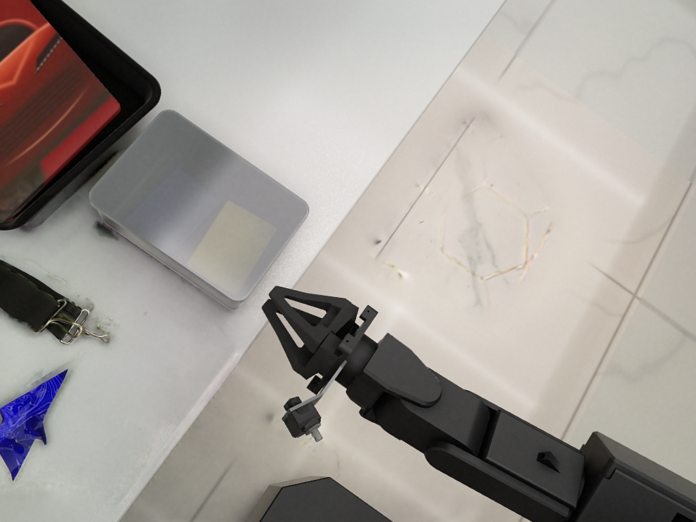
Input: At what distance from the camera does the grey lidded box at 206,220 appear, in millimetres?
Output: 747mm
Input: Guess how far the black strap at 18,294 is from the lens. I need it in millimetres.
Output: 742mm
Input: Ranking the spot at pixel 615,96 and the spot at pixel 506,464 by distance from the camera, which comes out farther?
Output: the spot at pixel 615,96
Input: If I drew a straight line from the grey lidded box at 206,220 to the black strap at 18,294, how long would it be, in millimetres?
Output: 219mm
